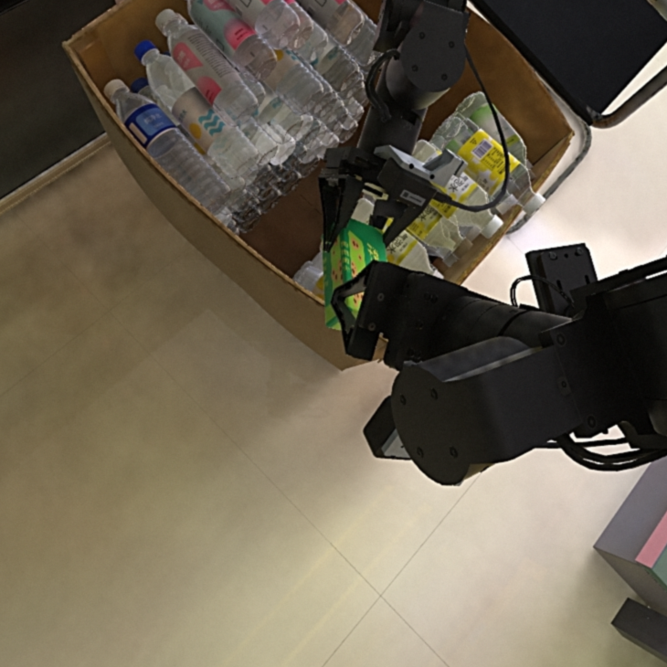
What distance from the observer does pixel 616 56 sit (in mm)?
800

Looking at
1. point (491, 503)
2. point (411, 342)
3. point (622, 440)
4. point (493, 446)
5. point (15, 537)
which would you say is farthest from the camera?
point (491, 503)

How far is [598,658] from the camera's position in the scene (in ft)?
3.560

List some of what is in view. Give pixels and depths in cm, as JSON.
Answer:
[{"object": "peach soda bottle", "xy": [246, 48], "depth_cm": 66.8}]

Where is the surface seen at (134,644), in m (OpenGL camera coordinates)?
(-0.359, -0.565, -0.946)

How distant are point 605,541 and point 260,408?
829mm

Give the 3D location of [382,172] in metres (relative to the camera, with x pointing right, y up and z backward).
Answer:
(0.045, 0.146, -0.435)

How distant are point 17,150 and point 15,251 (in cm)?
19.6

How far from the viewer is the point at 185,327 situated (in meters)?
1.040

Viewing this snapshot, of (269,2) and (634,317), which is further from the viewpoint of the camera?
(269,2)

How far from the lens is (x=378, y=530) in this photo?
1.047 metres

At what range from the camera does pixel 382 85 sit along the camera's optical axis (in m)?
0.473

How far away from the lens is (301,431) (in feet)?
3.443

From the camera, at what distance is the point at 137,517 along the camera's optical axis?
976mm

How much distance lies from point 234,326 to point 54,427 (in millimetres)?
382

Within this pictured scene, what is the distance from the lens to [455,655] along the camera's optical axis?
1036mm

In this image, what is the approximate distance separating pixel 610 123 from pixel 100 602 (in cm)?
121.3

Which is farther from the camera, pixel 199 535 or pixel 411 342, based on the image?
pixel 199 535
